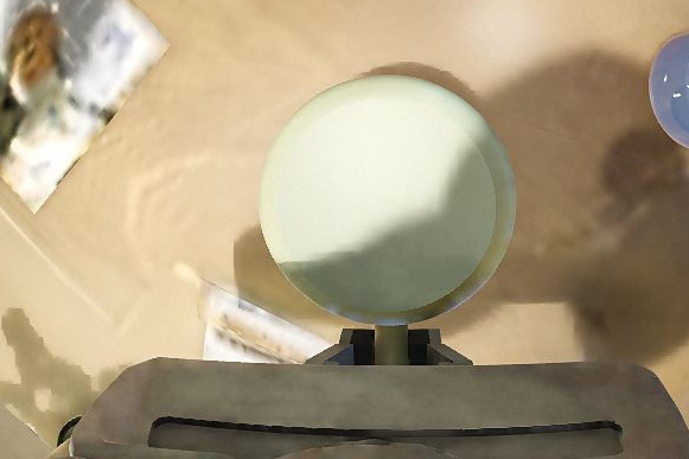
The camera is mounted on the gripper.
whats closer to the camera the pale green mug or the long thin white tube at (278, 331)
the pale green mug
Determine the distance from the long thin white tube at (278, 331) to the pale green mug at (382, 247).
13.2 cm
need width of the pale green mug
9.6 cm
